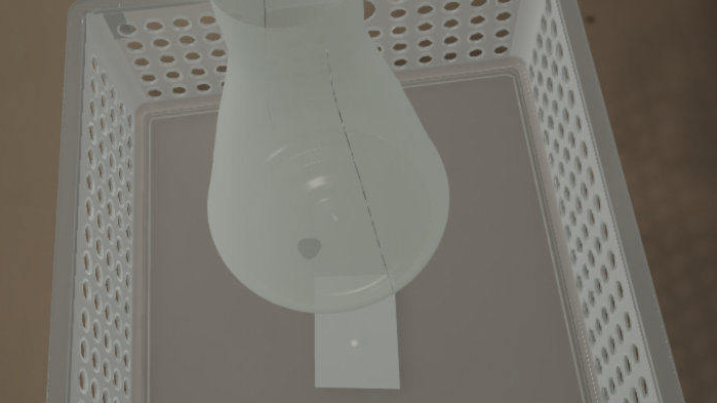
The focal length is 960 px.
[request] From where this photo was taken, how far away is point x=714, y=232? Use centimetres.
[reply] Looks like 42.3 cm.
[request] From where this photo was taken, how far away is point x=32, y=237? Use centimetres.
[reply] Looks like 44.3 cm.
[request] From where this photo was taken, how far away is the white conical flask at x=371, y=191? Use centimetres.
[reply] Looks like 35.2 cm.
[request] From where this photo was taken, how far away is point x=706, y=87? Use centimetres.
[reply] Looks like 45.8 cm.
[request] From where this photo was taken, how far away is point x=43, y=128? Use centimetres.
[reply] Looks like 47.2 cm.
